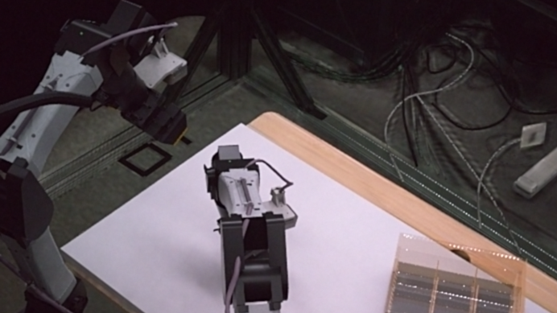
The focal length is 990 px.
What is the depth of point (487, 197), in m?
2.94
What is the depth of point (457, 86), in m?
3.34
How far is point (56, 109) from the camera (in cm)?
133.3
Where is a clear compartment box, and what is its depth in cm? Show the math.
Pixel: (425, 269)
Opposite edges: (389, 280), (524, 308)
Size in the image = √((524 − 389)² + (308 − 280)²) = 138 px
Real size ≈ 23.0 cm
Depth = focal length × real size / size in the image = 990 × 23.0 / 138 = 165.0 cm
